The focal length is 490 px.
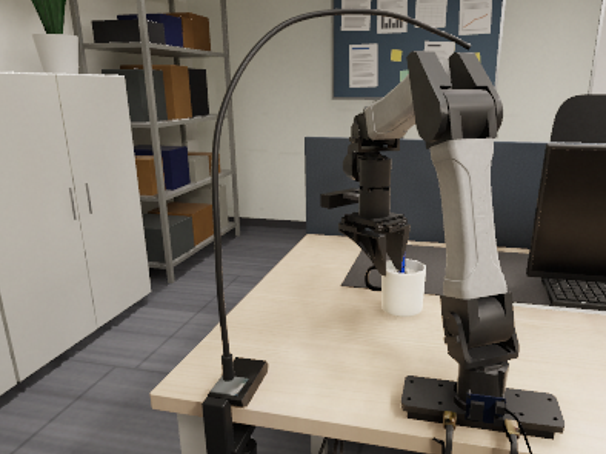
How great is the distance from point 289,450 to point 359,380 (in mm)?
1041

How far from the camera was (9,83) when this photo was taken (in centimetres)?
186.8

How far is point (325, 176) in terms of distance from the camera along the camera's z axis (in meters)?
1.363

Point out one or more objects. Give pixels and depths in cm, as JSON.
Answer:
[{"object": "white mug", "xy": [403, 287], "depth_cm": 87.6}]

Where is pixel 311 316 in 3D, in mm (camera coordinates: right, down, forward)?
(17, 169, 915)

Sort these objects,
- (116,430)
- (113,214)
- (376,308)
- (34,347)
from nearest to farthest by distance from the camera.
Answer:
(376,308)
(116,430)
(34,347)
(113,214)

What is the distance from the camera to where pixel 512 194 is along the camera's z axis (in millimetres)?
1230

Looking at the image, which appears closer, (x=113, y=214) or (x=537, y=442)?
(x=537, y=442)

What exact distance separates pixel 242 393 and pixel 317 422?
10.8 centimetres

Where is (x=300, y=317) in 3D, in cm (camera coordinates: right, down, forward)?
(-0.3, 17.0, 91.0)

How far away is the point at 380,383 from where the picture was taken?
27.48 inches

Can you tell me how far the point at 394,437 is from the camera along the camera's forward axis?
601 mm

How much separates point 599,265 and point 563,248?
8.1 cm

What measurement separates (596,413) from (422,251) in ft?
2.155

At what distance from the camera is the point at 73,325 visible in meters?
2.231

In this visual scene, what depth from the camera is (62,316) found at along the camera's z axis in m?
2.168

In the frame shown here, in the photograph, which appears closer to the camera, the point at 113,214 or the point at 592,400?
the point at 592,400

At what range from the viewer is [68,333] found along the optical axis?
220.7 cm
